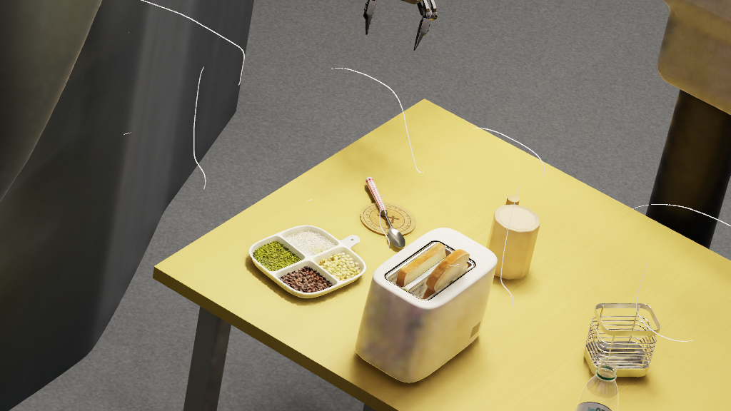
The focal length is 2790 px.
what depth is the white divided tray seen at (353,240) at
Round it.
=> Depth: 4.8 m.
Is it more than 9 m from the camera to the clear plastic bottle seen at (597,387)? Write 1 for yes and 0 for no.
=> 0
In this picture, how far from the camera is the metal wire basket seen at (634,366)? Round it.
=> The metal wire basket seen at (634,366) sits about 4.7 m away.
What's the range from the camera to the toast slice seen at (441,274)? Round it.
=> 4.4 m, roughly.
